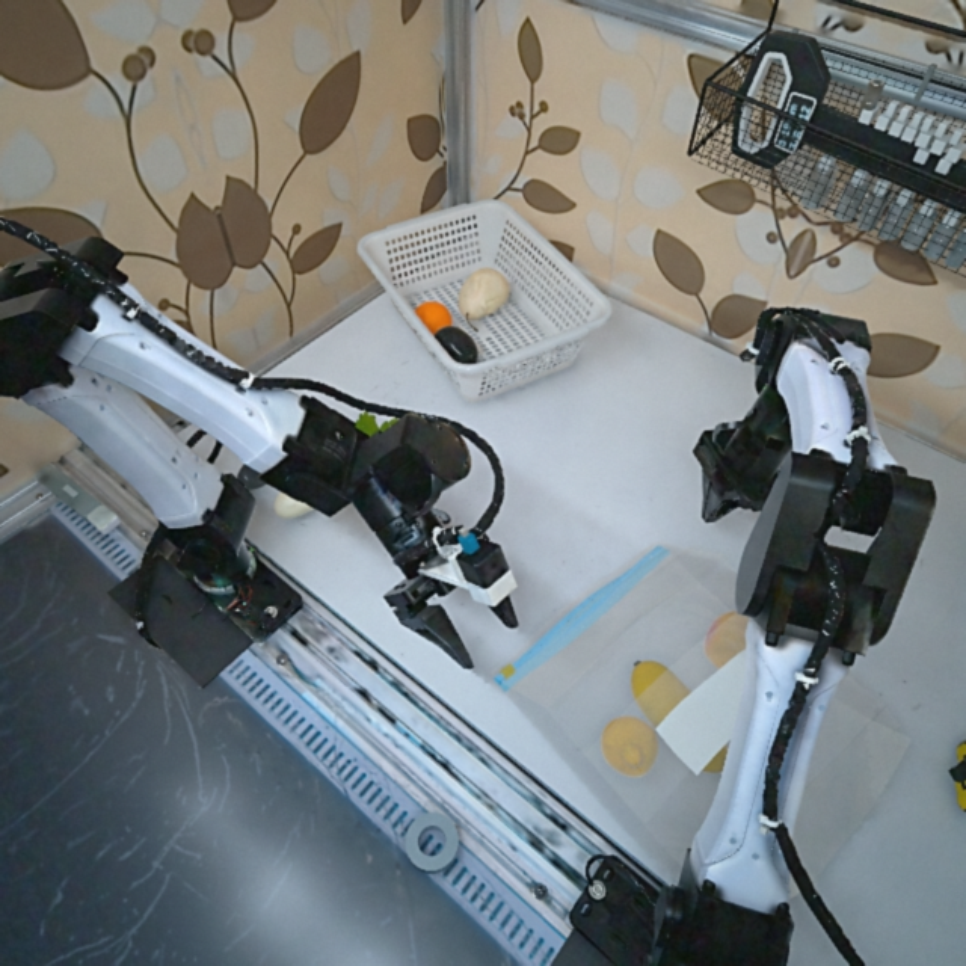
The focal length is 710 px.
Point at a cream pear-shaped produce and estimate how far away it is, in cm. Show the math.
Pixel: (479, 298)
Endpoints: (463, 315), (502, 273)
Span in the image = √((502 - 463)² + (315 - 273)²) = 57 px
Actual span ≈ 8.8 cm
Distance from the camera = focal length × actual span / span in the image = 710 × 8.8 / 57 = 109.6 cm
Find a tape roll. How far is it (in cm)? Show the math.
Pixel: (439, 823)
Endpoints: (406, 842), (458, 842)
Span in the image = 458 - 406 = 52 px
Actual span ≈ 4.7 cm
Distance from the camera = focal length × actual span / span in the image = 710 × 4.7 / 52 = 64.2 cm
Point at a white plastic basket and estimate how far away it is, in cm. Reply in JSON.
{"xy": [372, 243], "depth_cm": 108.5}
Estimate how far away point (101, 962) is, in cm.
60.1
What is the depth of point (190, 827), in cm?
66.6
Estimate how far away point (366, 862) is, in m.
0.650
